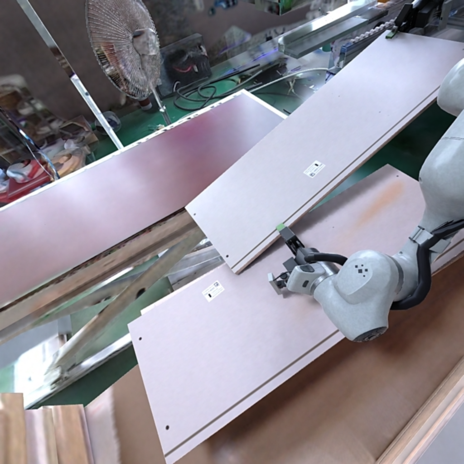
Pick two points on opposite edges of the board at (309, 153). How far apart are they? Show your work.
True size ≈ 102.3 cm
Opposite edges: (210, 241), (441, 39)
Size in pixels = √((441 − 210)² + (241 − 39)²) = 307 px
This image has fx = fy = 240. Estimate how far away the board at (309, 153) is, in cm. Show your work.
Distance = focal length × true size ÷ size in pixels = 240 × 102.3 ÷ 307 = 80.0 cm
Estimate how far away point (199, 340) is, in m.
0.650
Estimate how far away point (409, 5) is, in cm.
84.1
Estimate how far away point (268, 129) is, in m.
1.179
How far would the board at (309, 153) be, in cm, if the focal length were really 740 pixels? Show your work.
Distance = focal length × true size ÷ size in pixels = 740 × 102.3 ÷ 307 = 246.6 cm
